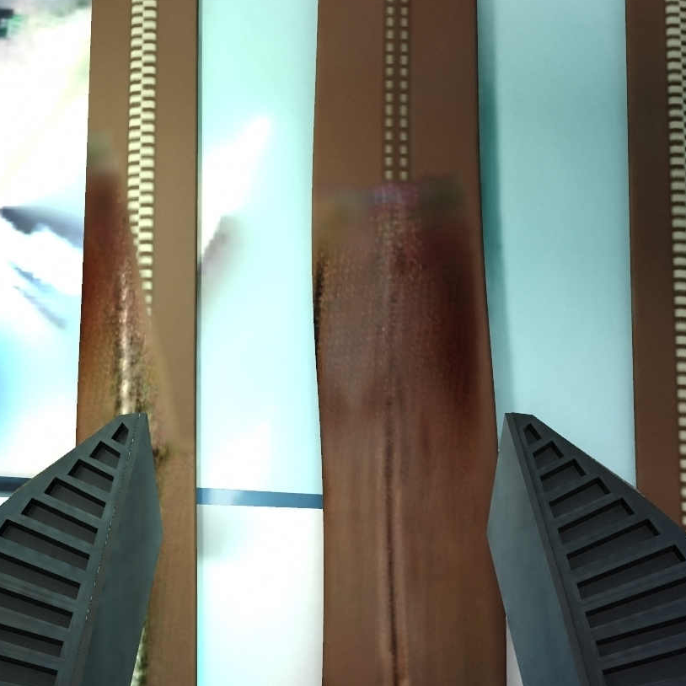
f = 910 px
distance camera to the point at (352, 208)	19.7 cm
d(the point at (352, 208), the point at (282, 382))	4.0 cm
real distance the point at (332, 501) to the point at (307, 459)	1.1 cm
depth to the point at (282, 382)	19.3 cm
